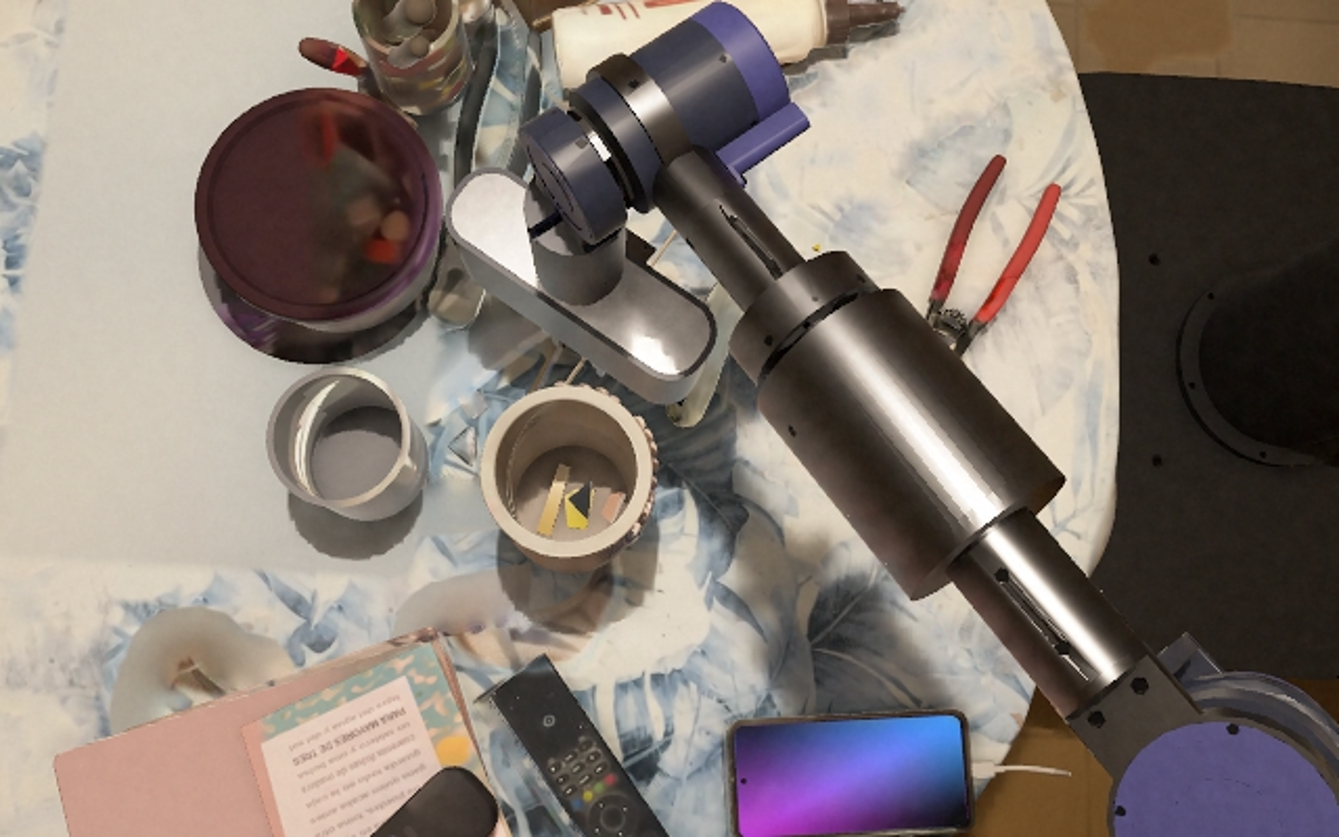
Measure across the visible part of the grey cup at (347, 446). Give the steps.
True span ≈ 7.8 cm
Endpoints: (299, 495), (397, 397)
Span in pixels = √((397 − 299)² + (495 − 397)²) = 139 px
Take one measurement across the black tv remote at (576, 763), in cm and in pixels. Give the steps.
True span ≈ 4.4 cm
Endpoints: (546, 784), (606, 743)
Span in pixels = √((606 − 546)² + (784 − 743)²) = 73 px
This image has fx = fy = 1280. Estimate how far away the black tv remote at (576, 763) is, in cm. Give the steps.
Depth = focal length × true span / span in pixels = 1280 × 4.4 / 73 = 77.2 cm
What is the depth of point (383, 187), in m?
0.791
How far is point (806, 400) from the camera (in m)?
0.466
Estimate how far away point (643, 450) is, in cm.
69.3
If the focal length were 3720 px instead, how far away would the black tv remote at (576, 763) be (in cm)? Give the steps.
Depth = focal length × true span / span in pixels = 3720 × 4.4 / 73 = 224.2 cm
